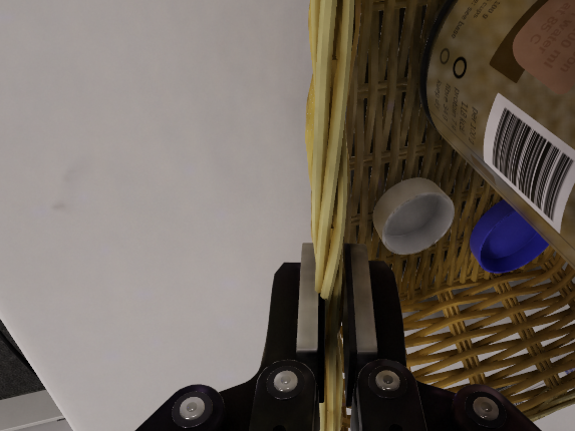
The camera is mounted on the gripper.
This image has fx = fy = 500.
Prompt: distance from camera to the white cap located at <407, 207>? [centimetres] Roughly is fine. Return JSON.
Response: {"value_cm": 19}

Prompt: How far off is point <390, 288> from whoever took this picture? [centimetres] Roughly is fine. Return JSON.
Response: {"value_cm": 13}

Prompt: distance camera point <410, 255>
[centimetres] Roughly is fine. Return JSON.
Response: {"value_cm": 21}

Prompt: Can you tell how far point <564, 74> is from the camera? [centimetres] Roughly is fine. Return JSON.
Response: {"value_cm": 10}

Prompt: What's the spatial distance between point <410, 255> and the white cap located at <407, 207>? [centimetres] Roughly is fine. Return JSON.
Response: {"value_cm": 3}

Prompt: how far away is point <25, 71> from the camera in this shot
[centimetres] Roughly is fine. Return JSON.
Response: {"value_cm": 15}

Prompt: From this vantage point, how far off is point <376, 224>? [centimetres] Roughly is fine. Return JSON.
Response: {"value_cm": 19}

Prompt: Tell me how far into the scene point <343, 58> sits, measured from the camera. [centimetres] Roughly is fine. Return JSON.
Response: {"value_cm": 8}

